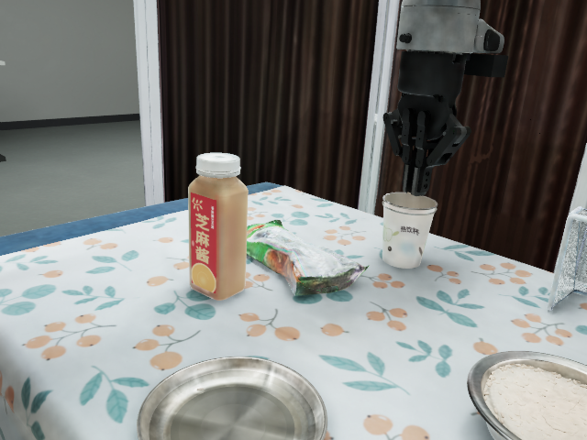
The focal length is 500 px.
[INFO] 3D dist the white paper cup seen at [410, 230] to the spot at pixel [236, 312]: 9.9 in.
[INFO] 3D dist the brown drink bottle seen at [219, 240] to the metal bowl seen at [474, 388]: 11.1 in.
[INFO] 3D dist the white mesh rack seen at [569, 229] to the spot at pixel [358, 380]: 11.5 in.
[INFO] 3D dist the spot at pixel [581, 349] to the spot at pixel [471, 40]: 13.7 in.
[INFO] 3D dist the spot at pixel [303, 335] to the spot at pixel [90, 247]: 13.3 in.
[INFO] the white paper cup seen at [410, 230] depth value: 25.3 in.
